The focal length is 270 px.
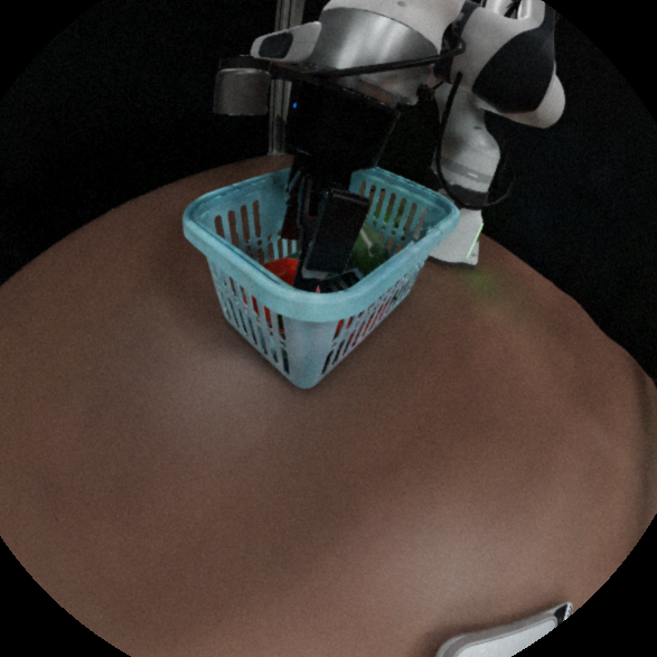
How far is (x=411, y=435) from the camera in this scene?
0.841 ft

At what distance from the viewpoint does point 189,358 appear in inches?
11.05

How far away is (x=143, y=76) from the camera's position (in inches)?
12.59

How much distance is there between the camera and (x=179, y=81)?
1.298 feet

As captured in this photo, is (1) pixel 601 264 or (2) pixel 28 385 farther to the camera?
(1) pixel 601 264

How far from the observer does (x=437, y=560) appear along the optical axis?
0.567ft

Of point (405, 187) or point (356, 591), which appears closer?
point (356, 591)

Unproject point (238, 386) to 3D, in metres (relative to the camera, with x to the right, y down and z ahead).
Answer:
(-0.095, 0.063, 0.269)

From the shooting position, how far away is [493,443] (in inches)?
9.98

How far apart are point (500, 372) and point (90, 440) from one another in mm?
523

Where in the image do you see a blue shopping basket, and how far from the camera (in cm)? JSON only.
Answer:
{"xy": [310, 315], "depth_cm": 15.3}

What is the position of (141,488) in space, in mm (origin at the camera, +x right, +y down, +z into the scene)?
(-179, 158, 182)

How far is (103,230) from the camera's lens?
1.424 feet

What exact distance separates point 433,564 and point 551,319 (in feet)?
1.598

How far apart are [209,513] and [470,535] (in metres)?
0.254

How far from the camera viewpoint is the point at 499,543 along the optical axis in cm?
17.8

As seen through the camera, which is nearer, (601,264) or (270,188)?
(270,188)

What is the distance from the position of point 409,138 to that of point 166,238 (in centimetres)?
62.2
